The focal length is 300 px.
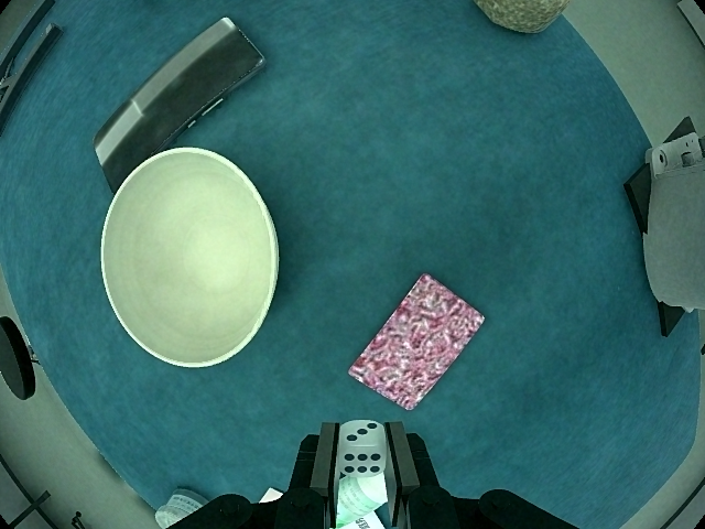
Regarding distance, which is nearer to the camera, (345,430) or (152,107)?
(345,430)

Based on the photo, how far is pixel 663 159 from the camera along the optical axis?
159 millimetres

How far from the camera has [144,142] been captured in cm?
17.3

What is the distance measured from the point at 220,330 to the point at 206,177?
0.092 metres

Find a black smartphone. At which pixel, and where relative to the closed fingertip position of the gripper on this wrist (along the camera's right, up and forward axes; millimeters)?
(176, 85), offset (-136, 205, 71)

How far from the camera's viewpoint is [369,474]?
92 mm

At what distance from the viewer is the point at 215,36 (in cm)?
16.4

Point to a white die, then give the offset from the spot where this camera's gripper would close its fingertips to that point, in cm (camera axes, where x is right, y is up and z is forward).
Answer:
(366, 438), offset (0.1, 0.8, -0.2)

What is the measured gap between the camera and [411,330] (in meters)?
0.186

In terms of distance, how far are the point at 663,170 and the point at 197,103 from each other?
402 mm

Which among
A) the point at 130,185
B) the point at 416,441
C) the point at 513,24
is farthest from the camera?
the point at 513,24

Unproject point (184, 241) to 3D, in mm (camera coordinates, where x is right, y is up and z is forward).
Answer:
(-115, 16, 182)

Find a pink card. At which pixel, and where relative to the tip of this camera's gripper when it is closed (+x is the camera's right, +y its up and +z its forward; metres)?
(423, 351), offset (0.043, 0.013, 0.090)

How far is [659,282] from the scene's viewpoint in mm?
165

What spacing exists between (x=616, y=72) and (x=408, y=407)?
5.609 ft

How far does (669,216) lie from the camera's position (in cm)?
14.5

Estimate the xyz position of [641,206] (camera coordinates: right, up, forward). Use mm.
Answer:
(249, 50, 166)

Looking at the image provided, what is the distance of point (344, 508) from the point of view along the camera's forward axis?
0.166m

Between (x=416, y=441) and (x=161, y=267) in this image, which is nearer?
(x=416, y=441)
